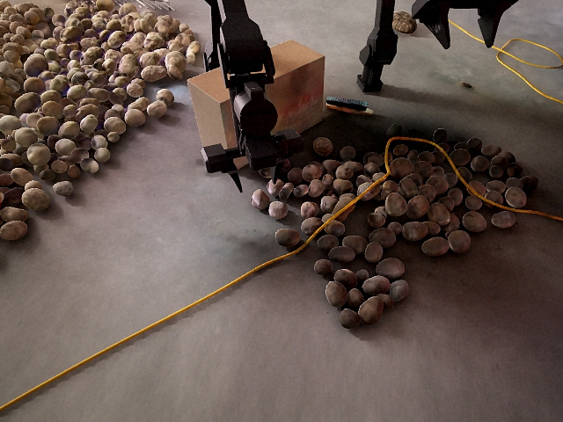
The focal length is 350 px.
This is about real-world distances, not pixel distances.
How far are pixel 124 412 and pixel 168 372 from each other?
0.07 metres

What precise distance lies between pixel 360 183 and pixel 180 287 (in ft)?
1.45

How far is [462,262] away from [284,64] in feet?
1.91

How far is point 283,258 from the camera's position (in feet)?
2.21

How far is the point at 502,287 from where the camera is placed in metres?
0.66

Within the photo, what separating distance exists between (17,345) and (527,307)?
0.87 m

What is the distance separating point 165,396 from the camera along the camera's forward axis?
0.52 metres

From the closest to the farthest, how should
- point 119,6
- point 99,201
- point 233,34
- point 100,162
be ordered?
point 233,34, point 99,201, point 100,162, point 119,6

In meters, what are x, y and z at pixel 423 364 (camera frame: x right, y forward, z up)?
(0.229, 0.562, -0.248)

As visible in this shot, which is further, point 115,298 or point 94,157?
point 94,157

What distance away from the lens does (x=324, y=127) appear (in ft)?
3.16

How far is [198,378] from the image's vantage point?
53.5 cm

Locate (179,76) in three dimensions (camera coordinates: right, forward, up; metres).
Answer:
(-0.315, 1.070, 0.415)

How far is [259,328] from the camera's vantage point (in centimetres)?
59.0

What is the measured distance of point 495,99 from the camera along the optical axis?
1092mm

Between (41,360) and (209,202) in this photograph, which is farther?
(209,202)

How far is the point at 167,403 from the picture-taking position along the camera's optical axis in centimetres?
51.1
